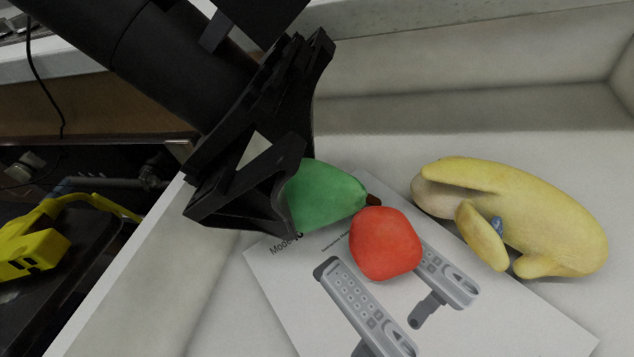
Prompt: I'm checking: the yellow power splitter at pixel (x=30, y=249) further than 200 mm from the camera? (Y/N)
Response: Y

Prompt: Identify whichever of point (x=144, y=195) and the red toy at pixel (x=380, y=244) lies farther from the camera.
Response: It's point (x=144, y=195).

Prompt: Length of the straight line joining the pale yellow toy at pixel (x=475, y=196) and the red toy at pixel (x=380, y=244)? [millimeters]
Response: It comes to 81 mm.

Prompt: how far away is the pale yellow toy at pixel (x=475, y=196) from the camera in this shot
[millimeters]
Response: It's 201 mm away.

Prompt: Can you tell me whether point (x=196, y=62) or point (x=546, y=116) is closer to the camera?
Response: Point (x=196, y=62), by the look of it.

